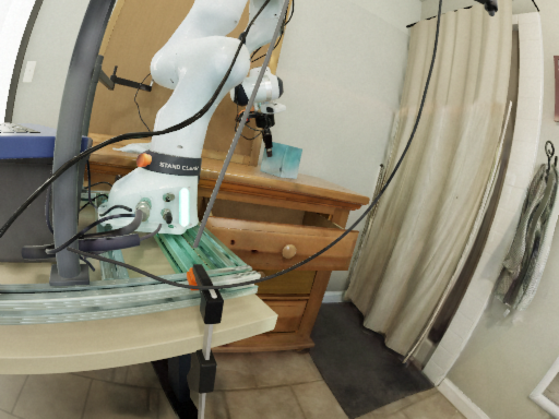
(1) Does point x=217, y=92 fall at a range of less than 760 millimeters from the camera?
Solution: yes
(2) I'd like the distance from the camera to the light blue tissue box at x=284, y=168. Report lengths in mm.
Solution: That's 1020 millimeters.
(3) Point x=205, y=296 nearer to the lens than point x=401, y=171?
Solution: yes
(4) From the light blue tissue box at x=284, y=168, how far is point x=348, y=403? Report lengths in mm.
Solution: About 1074 millimeters, straight-line.
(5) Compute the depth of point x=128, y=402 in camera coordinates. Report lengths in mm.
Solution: That's 705 millimeters.
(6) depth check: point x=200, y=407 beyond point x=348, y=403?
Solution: no
